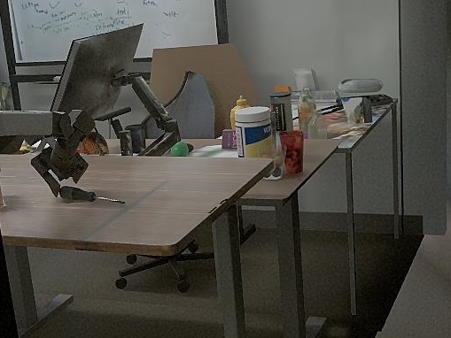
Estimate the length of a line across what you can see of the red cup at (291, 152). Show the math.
True span ≈ 14.3 cm
Edge pixels: (291, 130), (291, 173)
Span in pixels = 173 - 130 = 43 px
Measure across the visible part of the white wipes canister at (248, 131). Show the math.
True span ≈ 11.9 cm
Edge pixels: (235, 133), (271, 130)
Span in pixels = √((271 - 235)² + (133 - 130)²) = 36 px
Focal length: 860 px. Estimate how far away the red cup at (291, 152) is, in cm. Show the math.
Distance from the camera = focal length · true span / span in pixels = 860 · 14.3 / 43 = 286.0 cm
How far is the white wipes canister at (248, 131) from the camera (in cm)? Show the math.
Distance from the camera = focal length · true span / span in pixels = 860 · 11.9 / 36 = 284.3 cm
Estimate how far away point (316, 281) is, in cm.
379.4
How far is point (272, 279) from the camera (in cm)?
387.4
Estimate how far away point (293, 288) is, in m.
2.98
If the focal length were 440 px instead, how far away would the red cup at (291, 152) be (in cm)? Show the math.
Distance from the camera = focal length · true span / span in pixels = 440 · 14.3 / 43 = 146.3 cm
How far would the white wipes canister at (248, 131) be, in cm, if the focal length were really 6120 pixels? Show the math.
Distance from the camera = focal length · true span / span in pixels = 6120 · 11.9 / 36 = 2023.0 cm
